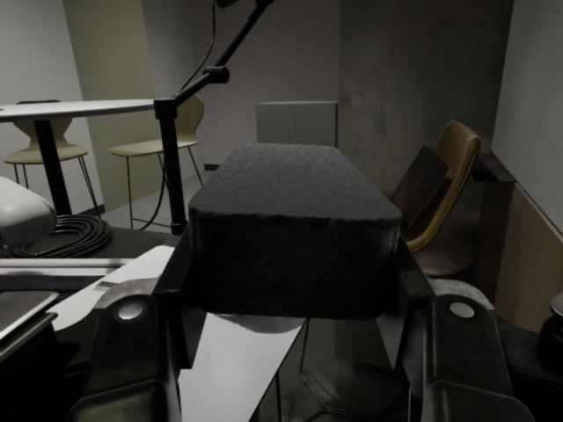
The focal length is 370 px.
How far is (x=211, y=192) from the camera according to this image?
0.10m

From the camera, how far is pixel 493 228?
0.97 metres

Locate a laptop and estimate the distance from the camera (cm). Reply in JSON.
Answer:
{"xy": [427, 178], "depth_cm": 92.5}

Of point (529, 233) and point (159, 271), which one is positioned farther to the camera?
point (529, 233)

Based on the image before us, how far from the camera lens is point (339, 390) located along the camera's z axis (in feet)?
4.62

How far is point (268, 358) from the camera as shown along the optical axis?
25.8 cm

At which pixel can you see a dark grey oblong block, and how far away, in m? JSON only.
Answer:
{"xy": [245, 217], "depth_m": 0.081}

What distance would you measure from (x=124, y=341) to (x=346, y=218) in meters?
0.05

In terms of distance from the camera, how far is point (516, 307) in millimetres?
707

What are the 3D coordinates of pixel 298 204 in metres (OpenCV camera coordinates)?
(0.004, -0.002, 0.090)

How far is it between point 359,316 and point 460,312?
28 mm

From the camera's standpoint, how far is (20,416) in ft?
0.20

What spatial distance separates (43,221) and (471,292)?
1.951 ft

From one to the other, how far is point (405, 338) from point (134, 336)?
5.5 centimetres

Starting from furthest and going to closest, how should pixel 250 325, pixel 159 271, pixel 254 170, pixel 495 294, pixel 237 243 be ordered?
pixel 495 294 → pixel 159 271 → pixel 250 325 → pixel 254 170 → pixel 237 243

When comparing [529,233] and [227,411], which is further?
[529,233]

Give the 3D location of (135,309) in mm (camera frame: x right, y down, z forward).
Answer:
(-27, 18, 68)

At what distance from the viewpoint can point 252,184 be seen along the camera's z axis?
4.24 inches

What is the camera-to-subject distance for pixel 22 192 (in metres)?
0.55
